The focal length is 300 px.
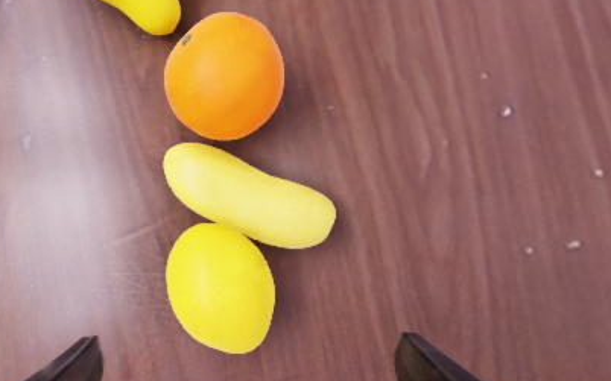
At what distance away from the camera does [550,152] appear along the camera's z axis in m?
0.275

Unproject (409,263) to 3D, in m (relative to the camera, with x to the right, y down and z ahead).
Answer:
(0.071, 0.054, 0.245)

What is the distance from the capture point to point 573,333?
0.899 feet

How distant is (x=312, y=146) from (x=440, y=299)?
0.485 feet

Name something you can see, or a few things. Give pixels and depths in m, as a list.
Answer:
- yellow lemon (213, 292): 0.151 m
- short banana (213, 188): 0.174 m
- orange (242, 66): 0.148 m

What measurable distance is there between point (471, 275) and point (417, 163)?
0.093 m

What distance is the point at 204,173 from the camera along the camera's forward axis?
173mm

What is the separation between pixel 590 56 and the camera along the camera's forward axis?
28.5 centimetres

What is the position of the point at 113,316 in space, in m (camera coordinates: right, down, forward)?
(-0.137, 0.089, 0.191)

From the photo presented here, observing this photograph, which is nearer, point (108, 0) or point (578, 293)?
point (108, 0)

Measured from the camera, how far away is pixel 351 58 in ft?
0.784

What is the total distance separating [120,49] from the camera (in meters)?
0.198

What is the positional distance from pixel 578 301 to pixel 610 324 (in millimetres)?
30

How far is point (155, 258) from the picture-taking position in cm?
20.0

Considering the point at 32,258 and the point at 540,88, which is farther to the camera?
the point at 540,88

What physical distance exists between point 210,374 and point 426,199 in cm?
20.3

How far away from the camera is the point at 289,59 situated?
0.747ft

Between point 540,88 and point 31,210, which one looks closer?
point 31,210
